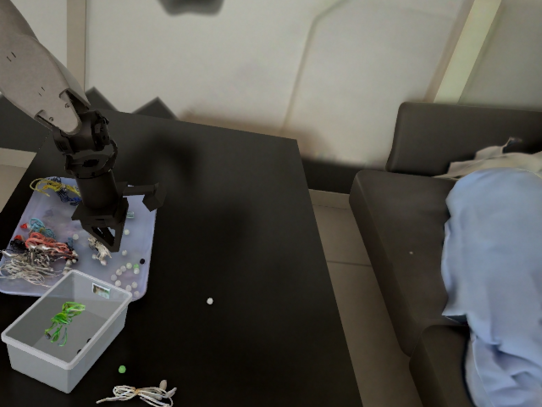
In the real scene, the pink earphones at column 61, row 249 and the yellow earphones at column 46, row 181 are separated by 20.4 cm, point to point.
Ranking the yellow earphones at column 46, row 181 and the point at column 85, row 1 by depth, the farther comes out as the point at column 85, row 1.
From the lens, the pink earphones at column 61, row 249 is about 101.3 cm away.
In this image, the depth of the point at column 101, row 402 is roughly 80.1 cm.
